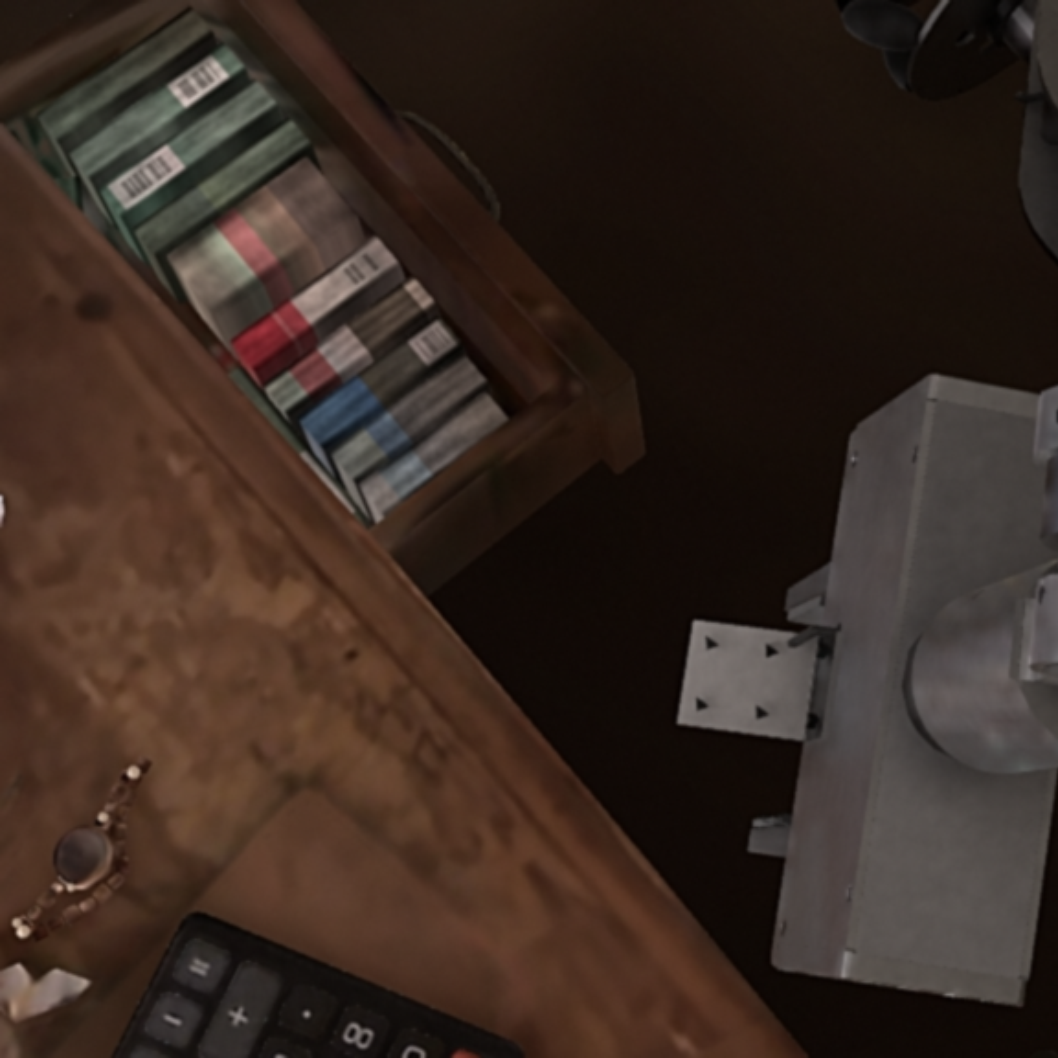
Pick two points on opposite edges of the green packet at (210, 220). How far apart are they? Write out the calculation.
Real span ≈ 9.2 cm
Edges: (154, 268), (308, 140)
Span in pixels = √((308 − 154)² + (268 − 140)²) = 200 px
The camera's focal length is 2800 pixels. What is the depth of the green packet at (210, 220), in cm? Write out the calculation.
Distance = focal length × real span / span in pixels = 2800 × 9.2 / 200 = 128.8 cm
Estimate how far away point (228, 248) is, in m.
1.273
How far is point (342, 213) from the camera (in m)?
1.277
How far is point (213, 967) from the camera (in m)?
0.916
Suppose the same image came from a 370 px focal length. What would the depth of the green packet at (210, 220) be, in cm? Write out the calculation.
Distance = focal length × real span / span in pixels = 370 × 9.2 / 200 = 17.0 cm
